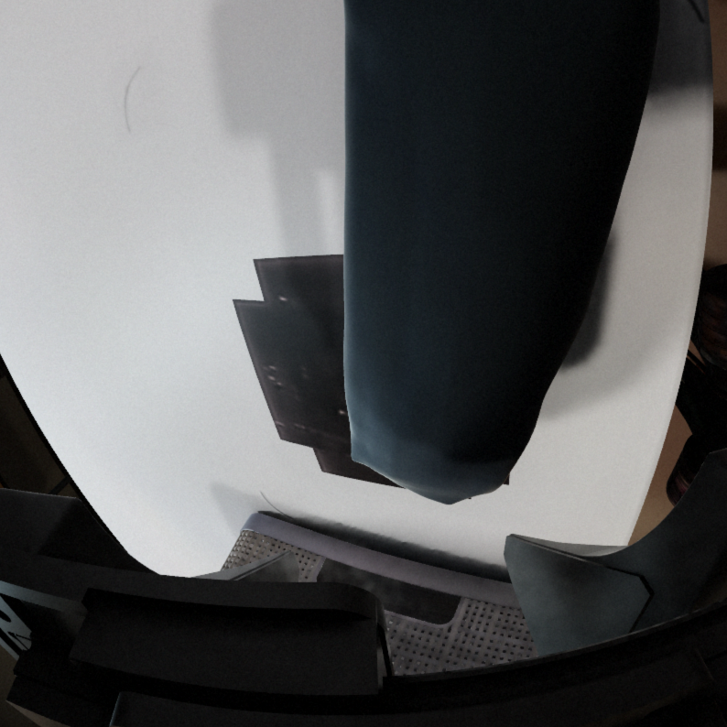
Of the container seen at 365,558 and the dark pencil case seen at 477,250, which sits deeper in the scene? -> container
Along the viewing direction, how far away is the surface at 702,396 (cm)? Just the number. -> 47.5
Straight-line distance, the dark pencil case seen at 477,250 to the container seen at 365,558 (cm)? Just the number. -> 26.9
